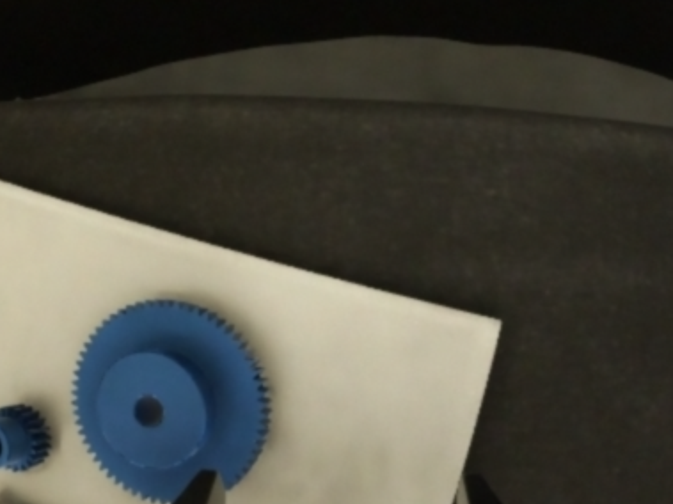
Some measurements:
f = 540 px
How far is the point at x=302, y=77 beyond the point at x=52, y=103 as seen from the camera? Roughly is fine. Say it as you would aloud.
Thirty-one inches
Tell me how far it is between the point at x=167, y=401 and the point at x=389, y=304. Roughly is fine. Say it as you would aloud.
Three inches
Estimate how far from the lens the point at x=370, y=419 is. Roughly is fine. Say it as you would aloud.
Six inches
If I drew a straight line from the point at x=370, y=419 to the large blue gear located at x=189, y=412, how long would it be? Roughly is fine. Say it as you would aloud.
Two inches
How much distance separates the camera from the large blue gear located at x=189, y=412? Roughly is fine. Say it as you would aloud.
Five inches
What distance separates the small blue gear located at x=16, y=430 from the camera? Roughly is fine. Say it as you would aloud.
Six inches
